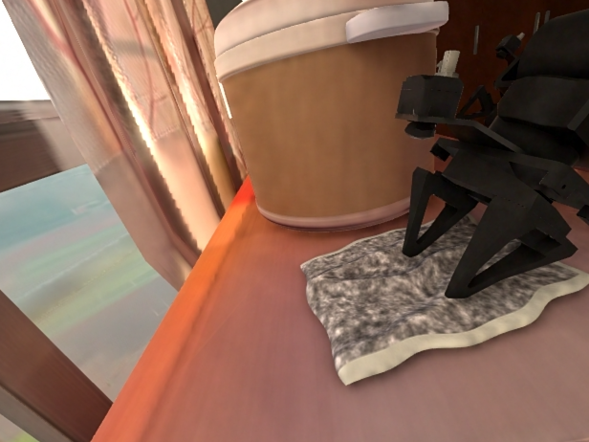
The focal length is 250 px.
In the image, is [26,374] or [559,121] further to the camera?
[26,374]

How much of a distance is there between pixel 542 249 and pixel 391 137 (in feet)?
0.51

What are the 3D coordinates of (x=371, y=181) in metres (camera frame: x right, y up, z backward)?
(0.085, 0.043, -0.267)

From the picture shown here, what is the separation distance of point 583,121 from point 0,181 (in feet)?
1.68

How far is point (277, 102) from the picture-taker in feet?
0.81

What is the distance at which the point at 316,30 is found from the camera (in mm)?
208

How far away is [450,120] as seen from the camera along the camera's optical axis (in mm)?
139

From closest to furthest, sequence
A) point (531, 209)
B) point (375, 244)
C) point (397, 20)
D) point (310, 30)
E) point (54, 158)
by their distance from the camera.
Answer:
point (531, 209) → point (397, 20) → point (310, 30) → point (375, 244) → point (54, 158)

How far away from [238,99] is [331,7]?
0.13 m

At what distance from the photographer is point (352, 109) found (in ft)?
0.77

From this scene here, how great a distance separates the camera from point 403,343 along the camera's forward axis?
158 millimetres

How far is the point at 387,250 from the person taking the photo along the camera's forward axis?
0.787 ft

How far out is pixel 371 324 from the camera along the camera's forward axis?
0.583ft

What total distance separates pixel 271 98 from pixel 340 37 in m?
0.08

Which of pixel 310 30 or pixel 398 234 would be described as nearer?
pixel 310 30

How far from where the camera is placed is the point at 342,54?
0.708ft

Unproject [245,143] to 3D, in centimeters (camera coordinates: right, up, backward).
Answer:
(-5.8, 9.6, -31.4)

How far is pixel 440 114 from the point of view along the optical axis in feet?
0.45

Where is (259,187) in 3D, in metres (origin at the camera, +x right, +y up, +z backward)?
(-0.043, 0.045, -0.334)

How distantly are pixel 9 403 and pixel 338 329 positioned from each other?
34.7 cm

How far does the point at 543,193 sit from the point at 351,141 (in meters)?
0.16

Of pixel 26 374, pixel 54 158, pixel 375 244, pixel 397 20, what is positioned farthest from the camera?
pixel 54 158

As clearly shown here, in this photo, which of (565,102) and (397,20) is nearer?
(565,102)
